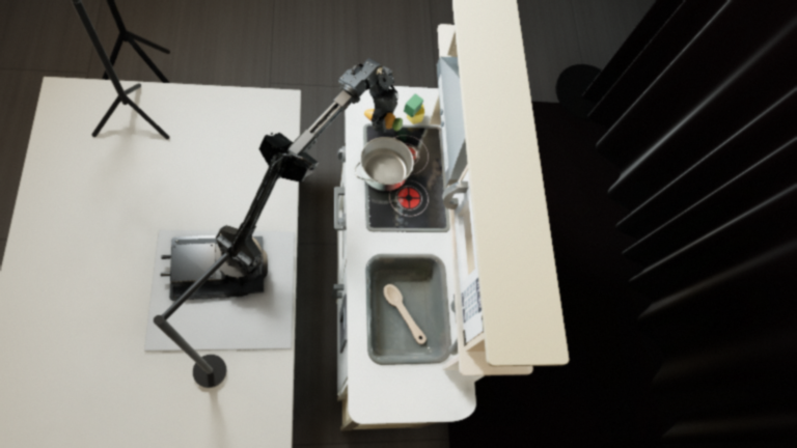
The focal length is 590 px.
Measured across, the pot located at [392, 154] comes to 0.4 ft.
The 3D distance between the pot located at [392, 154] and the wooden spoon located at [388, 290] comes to 1.1 ft.
